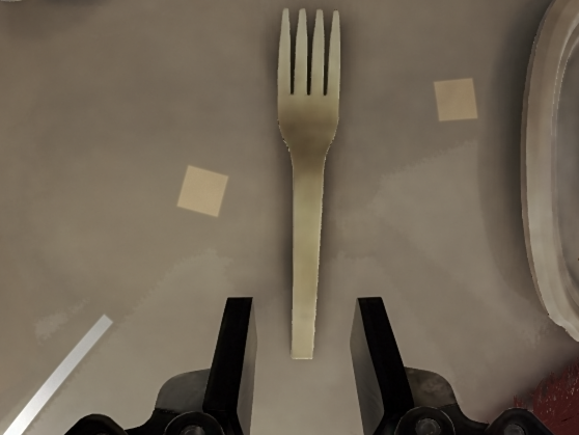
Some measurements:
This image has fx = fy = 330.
Robot, how far forward along the gripper's pointing direction is the paper plate at (525, 102) from your fingertips? A rough figure will do.
Answer: 5 cm.
What do the fingertips have to move, sideways, up/down and forward/back, to reach the spot at (252, 422)? A rough figure will do.
Answer: 3 cm left, 10 cm down, 2 cm forward.
Is the gripper's aim off the paper plate at (525, 102) by no more than 5 cm? (Y/N)
Answer: N.
Is the gripper's aim off the cream plastic fork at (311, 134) by no more than 2 cm? (Y/N)
Answer: N.
teleop check: sideways distance from claw to the spot at (456, 8)? A rough figure will do.
Answer: 7 cm right.
If I'm looking through this camera, how far away is the cream plastic fork? A rough figure will do.
Answer: 12 cm.
